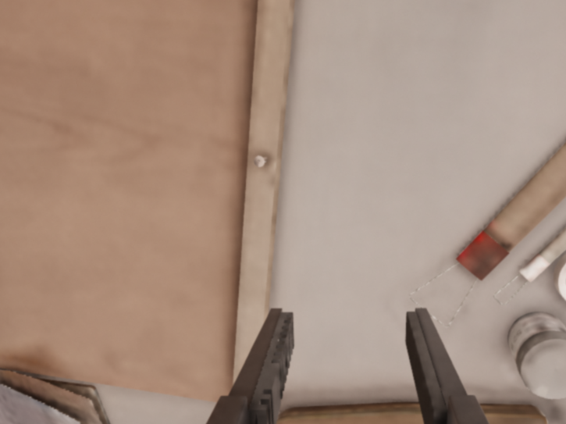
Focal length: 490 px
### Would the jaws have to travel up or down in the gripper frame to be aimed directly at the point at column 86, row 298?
Down.

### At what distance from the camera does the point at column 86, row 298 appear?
42.6 cm.

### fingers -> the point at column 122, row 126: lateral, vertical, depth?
Left: 17.7 cm / up: 5.2 cm / forward: 24.6 cm.

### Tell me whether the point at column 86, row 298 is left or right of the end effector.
Left.

